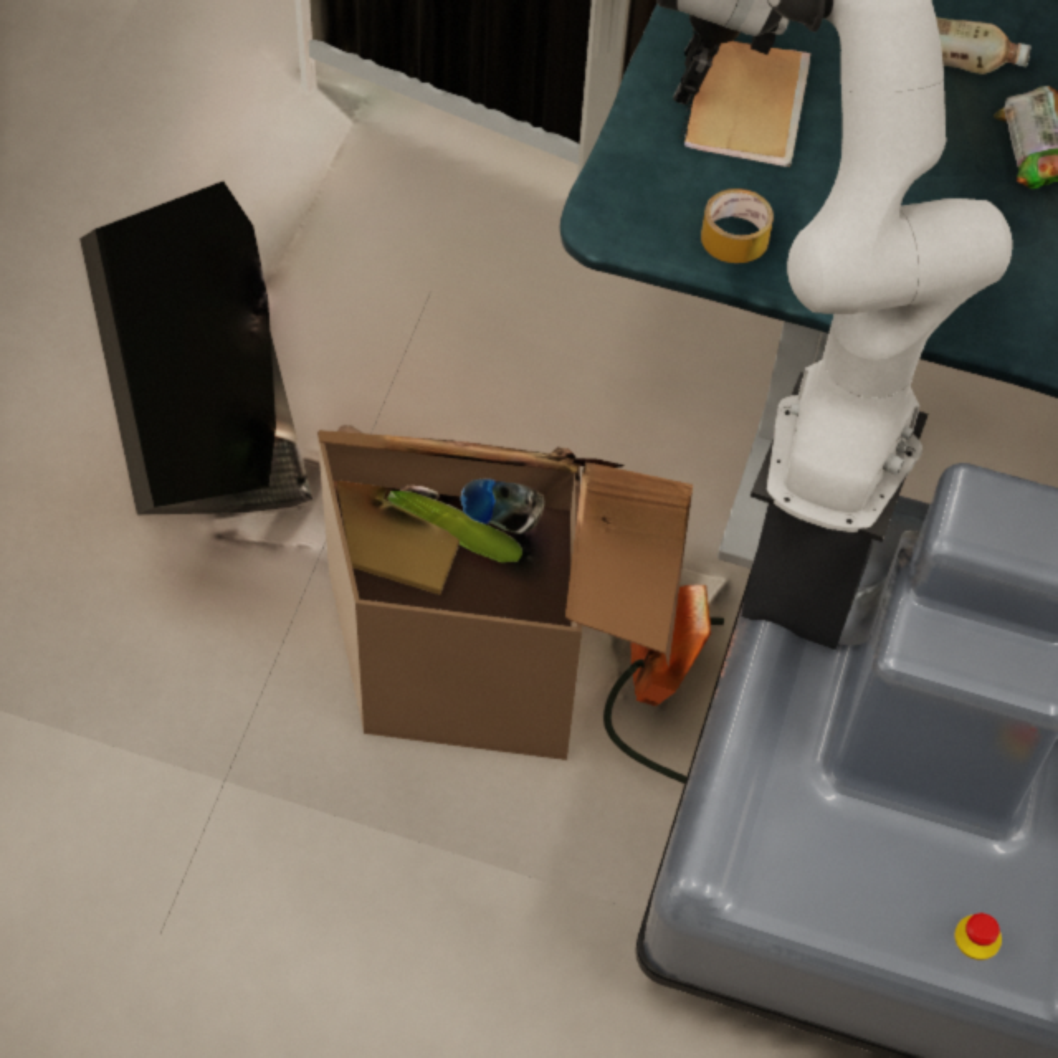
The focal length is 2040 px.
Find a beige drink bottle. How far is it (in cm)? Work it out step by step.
Position in the image: (974, 55)
Endpoints: (973, 72), (979, 21)
Apparent size = √((979 - 973)² + (72 - 21)²) = 51 px
Real size ≈ 7.1 cm
Depth = focal length · real size / apparent size = 2040 · 7.1 / 51 = 284.0 cm
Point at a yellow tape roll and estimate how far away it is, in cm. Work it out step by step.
Position in the image: (716, 238)
Endpoints: (729, 262), (743, 190)
Apparent size = √((743 - 729)² + (262 - 190)²) = 73 px
Real size ≈ 10.2 cm
Depth = focal length · real size / apparent size = 2040 · 10.2 / 73 = 285.0 cm
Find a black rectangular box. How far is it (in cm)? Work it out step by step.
Position in the image: (227, 424)
Endpoints: (107, 376), (272, 341)
Apparent size = √((272 - 107)² + (376 - 341)²) = 169 px
Real size ≈ 28.9 cm
Depth = focal length · real size / apparent size = 2040 · 28.9 / 169 = 348.9 cm
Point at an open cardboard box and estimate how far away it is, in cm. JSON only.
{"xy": [480, 686], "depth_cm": 297.2}
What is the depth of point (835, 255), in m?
2.230
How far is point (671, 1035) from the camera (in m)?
2.900
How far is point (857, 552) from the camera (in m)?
2.652
